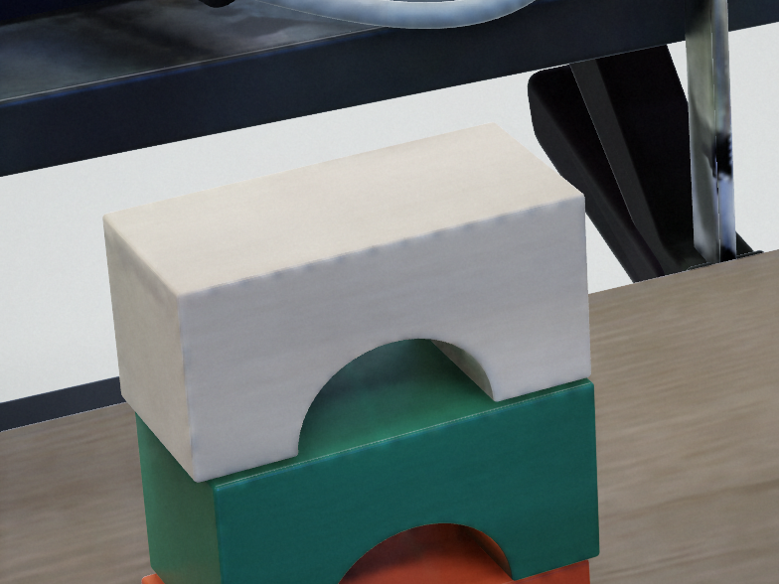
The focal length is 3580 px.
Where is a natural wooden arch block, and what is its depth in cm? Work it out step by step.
Pixel: (459, 237)
Edges: (117, 356), (586, 244)
Apparent size = √((586 − 117)² + (356 − 244)²) = 482 px
Physical size ≈ 6.7 cm
Distance = focal length × physical size / apparent size = 3580 × 6.7 / 482 = 49.8 cm
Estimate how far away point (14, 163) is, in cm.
70.6
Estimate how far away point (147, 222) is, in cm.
49.5
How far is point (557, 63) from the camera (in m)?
0.743
